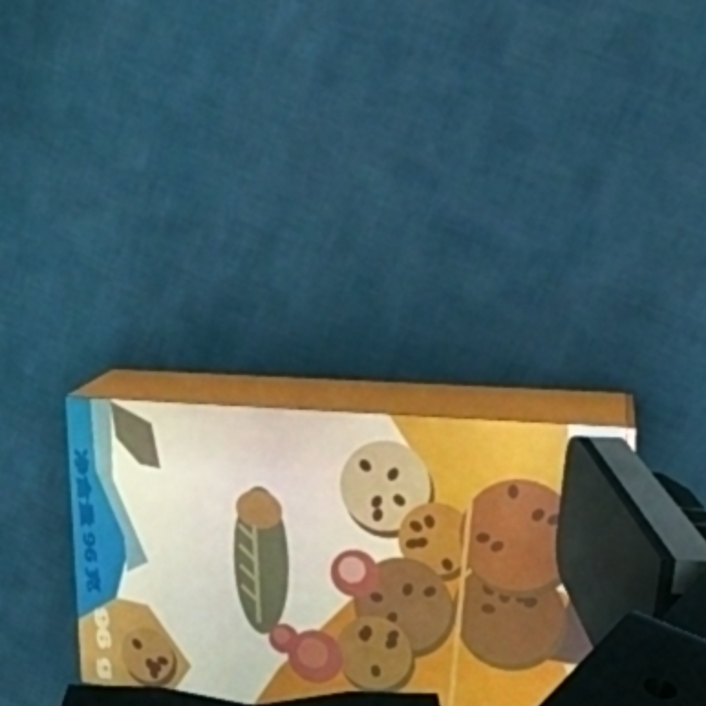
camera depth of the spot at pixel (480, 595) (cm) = 26.2
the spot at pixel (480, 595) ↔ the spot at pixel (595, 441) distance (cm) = 12.9
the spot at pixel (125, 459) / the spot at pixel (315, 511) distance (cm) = 5.4
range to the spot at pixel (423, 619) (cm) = 26.7
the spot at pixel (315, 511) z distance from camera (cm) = 26.7
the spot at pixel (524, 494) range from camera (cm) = 25.2
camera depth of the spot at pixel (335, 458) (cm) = 26.2
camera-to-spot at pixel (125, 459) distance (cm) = 27.7
